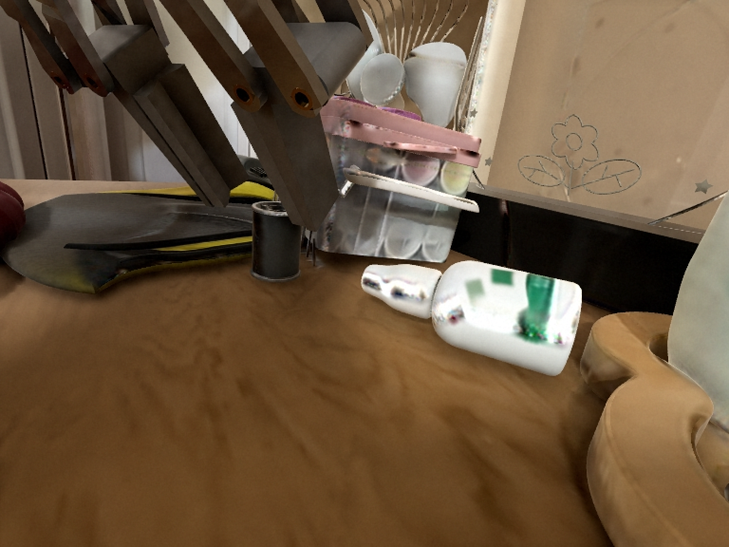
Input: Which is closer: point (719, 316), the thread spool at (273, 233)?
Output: point (719, 316)
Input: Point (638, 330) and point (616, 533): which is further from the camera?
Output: point (638, 330)
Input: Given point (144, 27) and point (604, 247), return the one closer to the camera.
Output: point (144, 27)
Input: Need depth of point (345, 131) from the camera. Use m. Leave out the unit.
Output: 0.177
